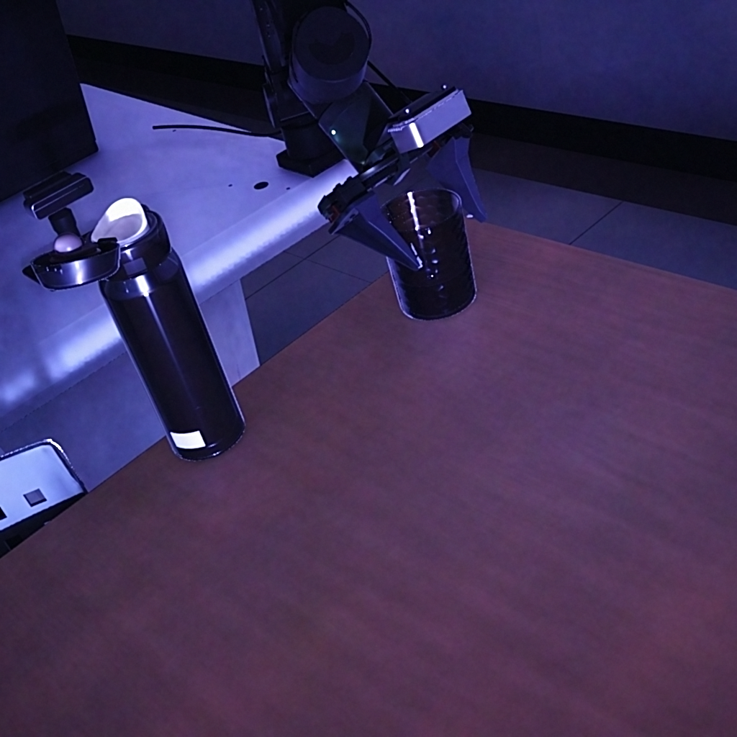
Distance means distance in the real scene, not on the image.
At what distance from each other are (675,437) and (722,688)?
8.31 inches

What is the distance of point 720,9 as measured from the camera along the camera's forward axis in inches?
86.55

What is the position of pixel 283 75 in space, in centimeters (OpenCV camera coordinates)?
(-9.9, -34.1, 114.6)

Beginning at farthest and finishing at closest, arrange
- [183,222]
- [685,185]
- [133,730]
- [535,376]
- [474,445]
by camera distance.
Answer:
[685,185] → [183,222] → [535,376] → [474,445] → [133,730]

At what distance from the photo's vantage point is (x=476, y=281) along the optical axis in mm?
949

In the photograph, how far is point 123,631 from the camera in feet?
2.29

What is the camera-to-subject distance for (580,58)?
2.55 m

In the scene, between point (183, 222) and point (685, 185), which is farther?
point (685, 185)

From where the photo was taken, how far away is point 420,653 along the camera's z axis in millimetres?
624

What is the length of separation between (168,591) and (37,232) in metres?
0.71

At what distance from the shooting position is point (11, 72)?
1291 millimetres

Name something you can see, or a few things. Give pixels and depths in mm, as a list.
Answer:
- black bottle lid [111, 244]: 700 mm
- dark insulated bottle [179, 381]: 778 mm

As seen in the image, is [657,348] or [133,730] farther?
[657,348]

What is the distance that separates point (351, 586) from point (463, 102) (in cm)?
39.9

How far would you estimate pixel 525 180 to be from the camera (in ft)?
8.77

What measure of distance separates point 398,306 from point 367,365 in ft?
0.29

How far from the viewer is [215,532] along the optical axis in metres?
0.76

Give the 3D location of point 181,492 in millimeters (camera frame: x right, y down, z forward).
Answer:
(-152, 101, 802)
